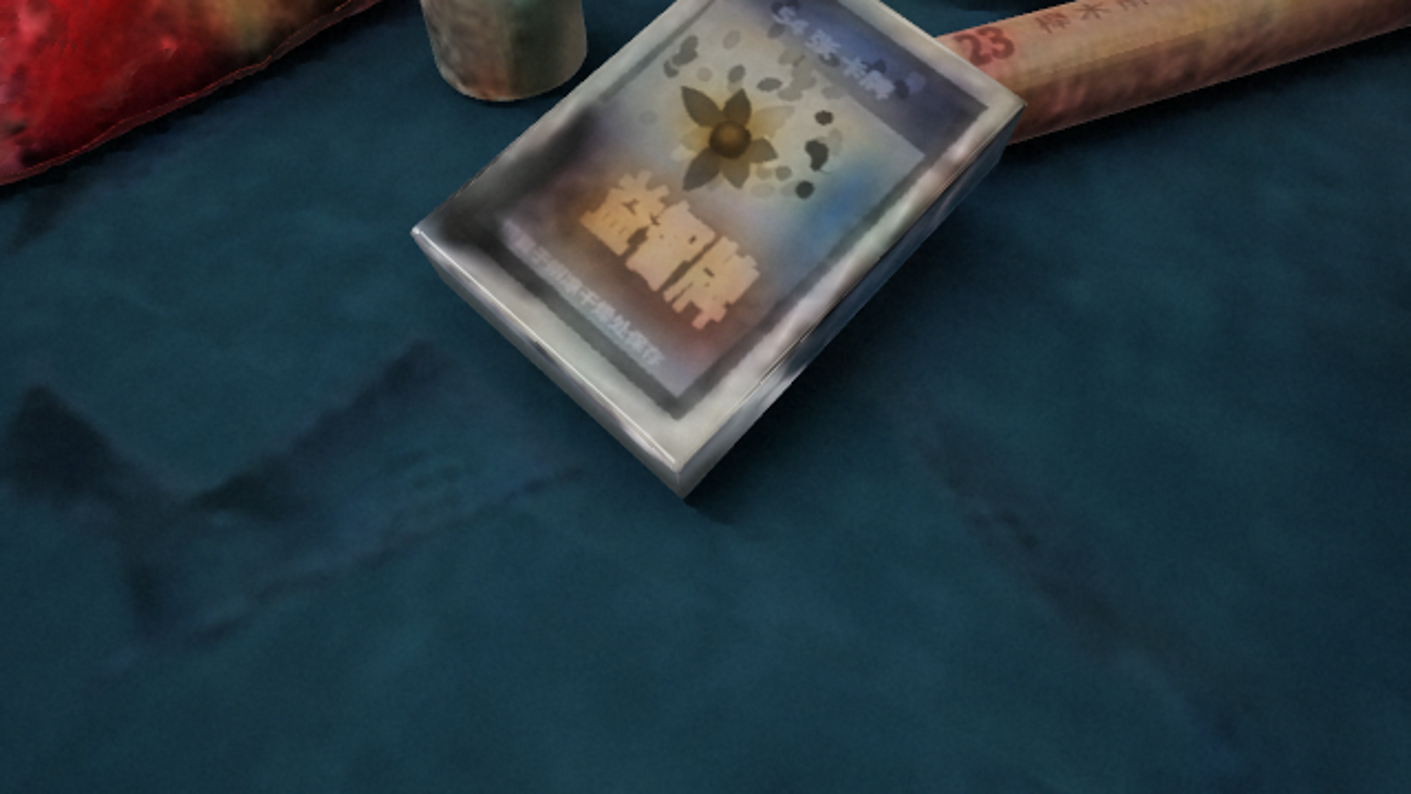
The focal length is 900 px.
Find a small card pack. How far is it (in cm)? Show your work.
Pixel: (680, 181)
Opposite edges: (600, 66), (860, 308)
Apparent size = sqrt((860 - 600)^2 + (308 - 66)^2) = 355 px
Actual size ≈ 6.2 cm
Depth = focal length * actual size / apparent size = 900 * 6.2 / 355 = 15.7 cm
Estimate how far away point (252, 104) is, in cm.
22.9
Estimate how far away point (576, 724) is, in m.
0.129
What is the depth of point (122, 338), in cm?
17.8
